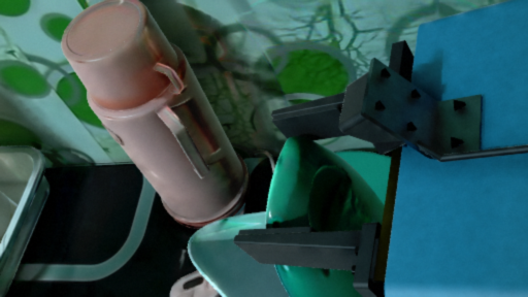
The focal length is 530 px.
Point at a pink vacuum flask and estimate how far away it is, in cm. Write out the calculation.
Position in the image: (185, 170)
Endpoints: (137, 167), (218, 119)
Size in pixels = sqrt((218 - 137)^2 + (167 - 119)^2) = 94 px
True size: about 10.1 cm
Depth = focal length * true size / size in pixels = 530 * 10.1 / 94 = 56.9 cm
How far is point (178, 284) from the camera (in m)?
0.614
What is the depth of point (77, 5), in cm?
53.6
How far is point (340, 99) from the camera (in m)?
0.269
